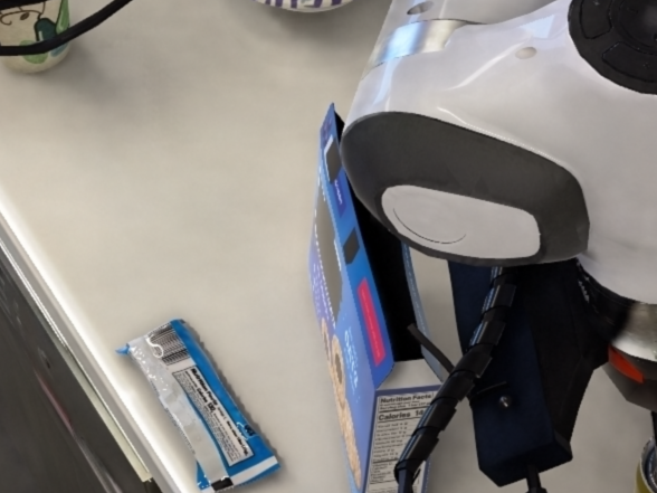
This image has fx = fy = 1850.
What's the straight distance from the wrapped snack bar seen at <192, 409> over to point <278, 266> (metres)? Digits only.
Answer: 0.14
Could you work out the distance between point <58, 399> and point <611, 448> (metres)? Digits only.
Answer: 0.44
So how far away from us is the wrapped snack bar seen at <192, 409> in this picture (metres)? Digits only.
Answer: 1.17
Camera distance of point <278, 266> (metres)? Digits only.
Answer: 1.26
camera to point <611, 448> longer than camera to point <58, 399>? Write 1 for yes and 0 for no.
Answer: 0
